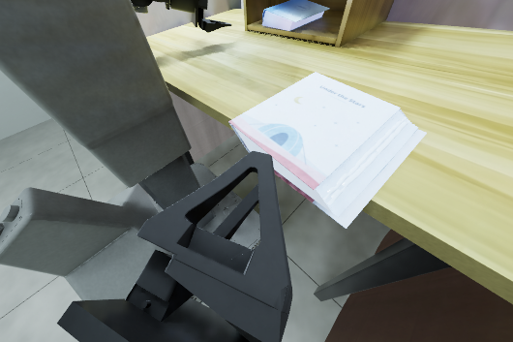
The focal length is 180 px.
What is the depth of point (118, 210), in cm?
48.1
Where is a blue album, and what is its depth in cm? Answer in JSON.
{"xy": [284, 13], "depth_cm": 50.4}
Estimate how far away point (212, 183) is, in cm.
10.1
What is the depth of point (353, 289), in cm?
42.7
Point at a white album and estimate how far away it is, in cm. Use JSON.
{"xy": [359, 142], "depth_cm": 20.3}
